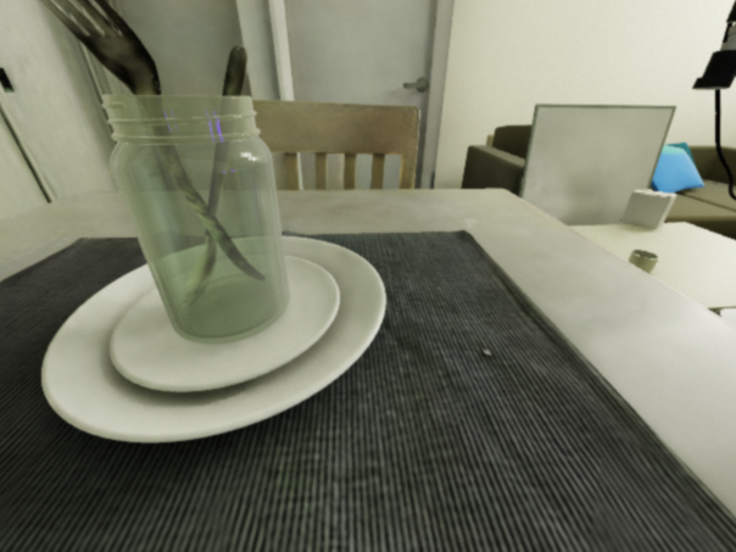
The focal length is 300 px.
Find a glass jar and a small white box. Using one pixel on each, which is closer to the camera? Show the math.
Glass jar: pixel (210, 171), depth ~ 13.2 cm
Small white box: pixel (661, 204), depth ~ 113.5 cm
Comparison: 13.2 < 113.5
Answer: glass jar
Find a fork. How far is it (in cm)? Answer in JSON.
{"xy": [137, 78], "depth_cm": 11.7}
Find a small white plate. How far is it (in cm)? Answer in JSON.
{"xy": [148, 321], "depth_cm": 19.3}
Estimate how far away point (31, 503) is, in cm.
11.8
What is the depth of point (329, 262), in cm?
26.4
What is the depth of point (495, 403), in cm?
15.9
